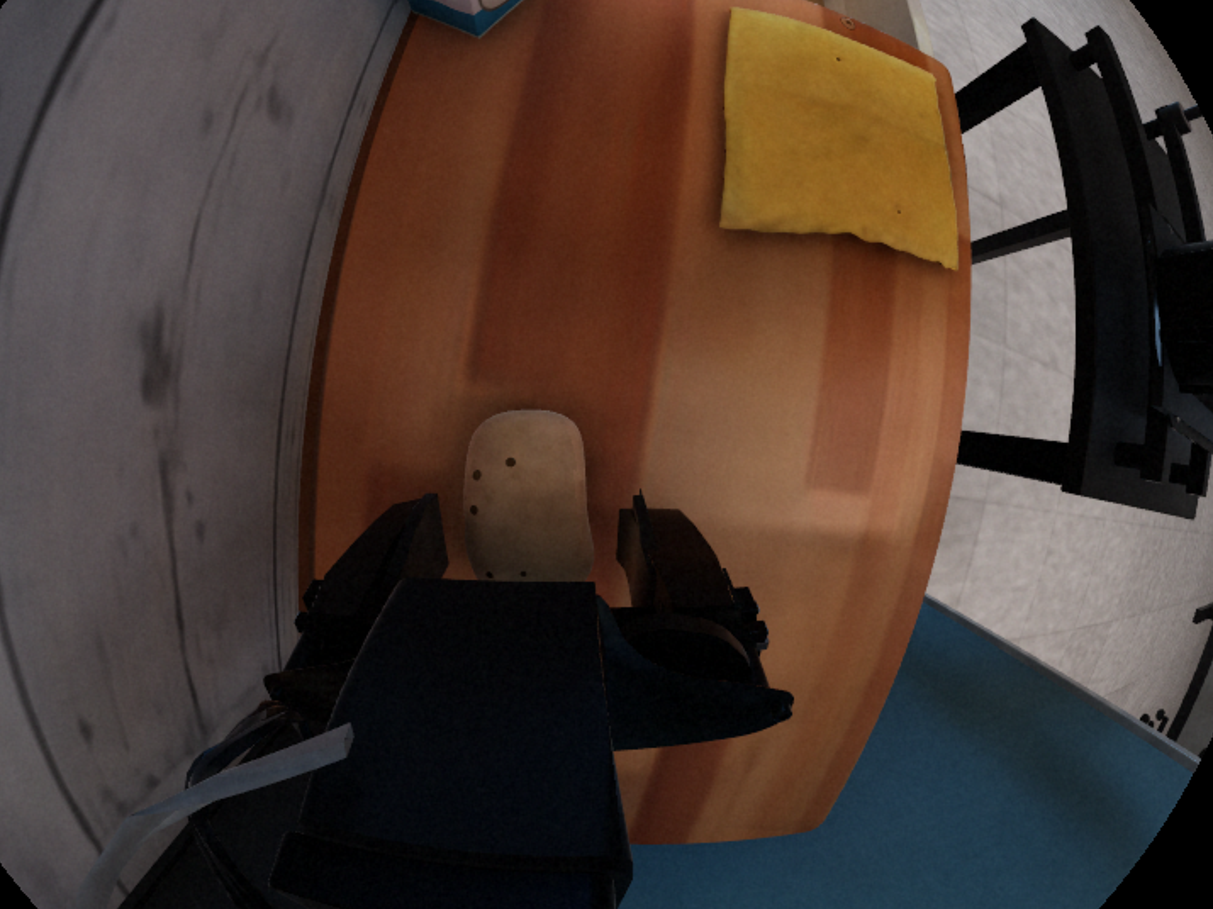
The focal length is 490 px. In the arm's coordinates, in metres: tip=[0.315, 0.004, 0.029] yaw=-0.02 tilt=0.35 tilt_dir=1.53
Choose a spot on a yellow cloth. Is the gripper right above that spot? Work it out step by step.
Yellow cloth: pixel (789, 104)
Going straight down, the gripper lands at: (539, 512)
Gap right in the picture ≈ 0.093 m
Gap up in the picture ≈ 0.151 m
Picture right, in the arm's axes = (cos(yaw), sin(yaw)) = (cos(-0.02), sin(-0.02)) = (1.000, -0.020)
Picture up, in the arm's axes = (-sin(yaw), cos(yaw)) = (0.020, 1.000)
Move = gap right * picture right + gap up * picture up = 0.093 * (1.000, -0.020) + 0.151 * (0.020, 1.000) = (0.096, 0.149) m
New position = tip + move = (0.315, 0.004) + (0.096, 0.149) = (0.411, 0.153) m
Length of the move = sqrt(0.096^2 + 0.149^2) = 0.177 m
Lined up (within 0.02 m)? 0.177 >= 0.02, so no
